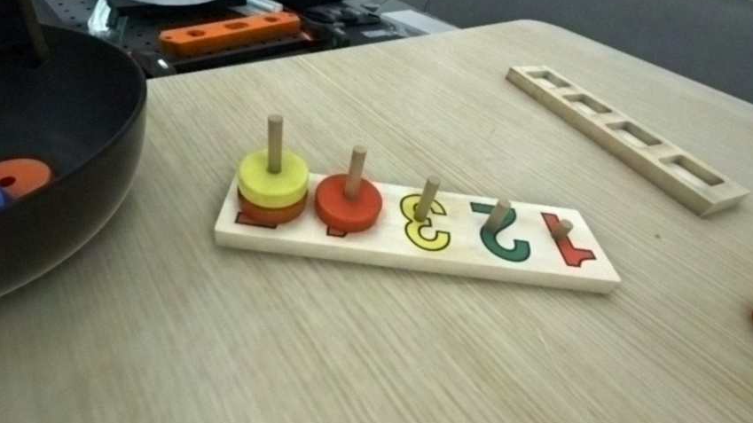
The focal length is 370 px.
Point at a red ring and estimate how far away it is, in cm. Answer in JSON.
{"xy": [334, 207], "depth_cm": 19.3}
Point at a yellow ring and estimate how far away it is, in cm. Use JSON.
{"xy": [285, 188], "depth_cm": 18.3}
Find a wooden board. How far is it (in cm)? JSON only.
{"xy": [506, 230], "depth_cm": 21.5}
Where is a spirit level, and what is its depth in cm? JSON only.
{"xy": [289, 22], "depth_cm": 51.6}
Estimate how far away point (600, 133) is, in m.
0.329
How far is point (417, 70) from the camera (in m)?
0.398
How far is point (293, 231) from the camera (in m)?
0.191
